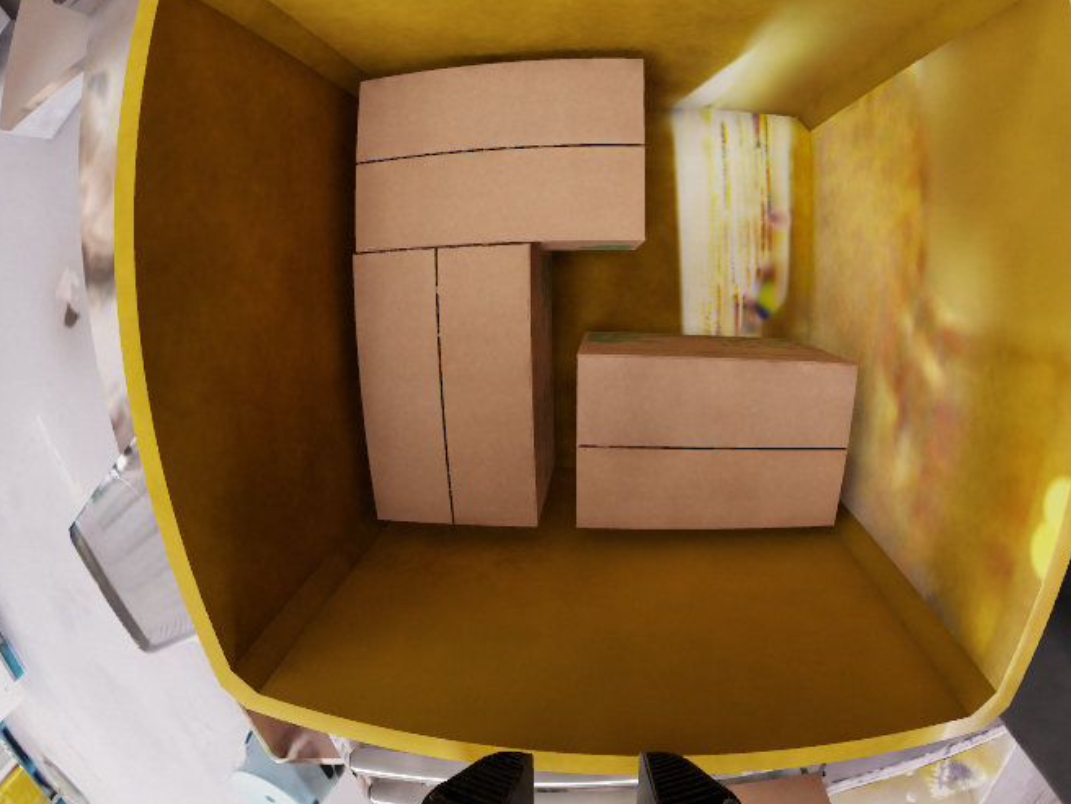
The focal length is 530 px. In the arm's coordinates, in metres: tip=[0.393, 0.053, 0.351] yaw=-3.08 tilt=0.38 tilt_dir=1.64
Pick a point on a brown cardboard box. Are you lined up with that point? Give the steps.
Brown cardboard box: pixel (544, 200)
Where the gripper would land: (595, 471)
Gap right in the picture ≈ -0.028 m
Gap up in the picture ≈ 0.206 m
Picture right, in the arm's axes = (cos(yaw), sin(yaw)) = (cos(-3.08), sin(-3.08)) = (-0.998, -0.062)
Picture up, in the arm's axes = (-sin(yaw), cos(yaw)) = (0.062, -0.998)
Move = gap right × picture right + gap up × picture up = -0.028 × (-0.998, -0.062) + 0.206 × (0.062, -0.998) = (0.041, -0.204) m
New position = tip + move = (0.393, 0.053) + (0.041, -0.204) = (0.434, -0.151) m
Distance to move = √(0.041² + (-0.204)²) = 0.208 m
Lined up (within 0.02 m)? 0.208 ≥ 0.02, so no
